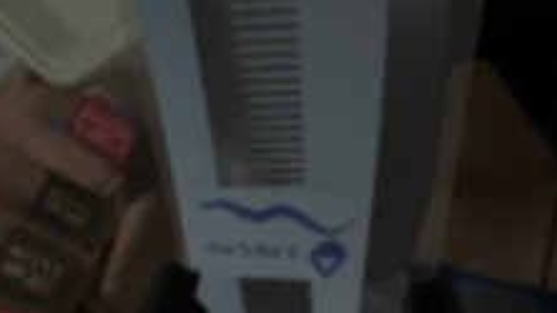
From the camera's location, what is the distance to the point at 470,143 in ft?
0.96

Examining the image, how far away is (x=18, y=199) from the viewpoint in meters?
0.32

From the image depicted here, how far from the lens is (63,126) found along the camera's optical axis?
34.7 centimetres

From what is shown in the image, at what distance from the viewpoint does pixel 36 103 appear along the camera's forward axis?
34.3 cm

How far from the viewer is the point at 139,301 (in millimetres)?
321

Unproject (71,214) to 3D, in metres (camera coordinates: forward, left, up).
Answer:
(0.344, 0.153, -0.048)

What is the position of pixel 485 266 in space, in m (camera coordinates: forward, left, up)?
(0.297, -0.163, -0.087)

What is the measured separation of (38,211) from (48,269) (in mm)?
50

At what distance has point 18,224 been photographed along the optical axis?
299 millimetres

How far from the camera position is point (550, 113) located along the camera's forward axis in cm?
70.8

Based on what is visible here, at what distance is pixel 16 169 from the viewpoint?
33.5cm

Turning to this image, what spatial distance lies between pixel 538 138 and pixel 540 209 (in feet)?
0.16

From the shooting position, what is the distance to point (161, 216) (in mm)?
357

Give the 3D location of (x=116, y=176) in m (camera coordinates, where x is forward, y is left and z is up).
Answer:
(0.364, 0.127, -0.020)
